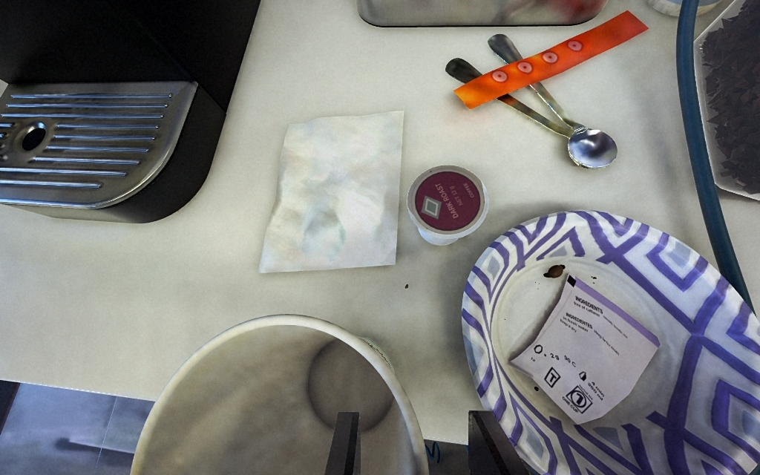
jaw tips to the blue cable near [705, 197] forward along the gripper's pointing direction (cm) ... 9
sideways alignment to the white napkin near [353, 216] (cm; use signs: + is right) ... -3
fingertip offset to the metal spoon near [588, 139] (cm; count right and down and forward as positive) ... 15, -13, 13
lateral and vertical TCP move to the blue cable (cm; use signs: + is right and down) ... 20, -9
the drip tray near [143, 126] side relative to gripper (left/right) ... left
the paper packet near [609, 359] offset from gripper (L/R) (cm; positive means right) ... 13
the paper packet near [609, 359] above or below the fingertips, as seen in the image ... above
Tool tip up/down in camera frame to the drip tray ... up
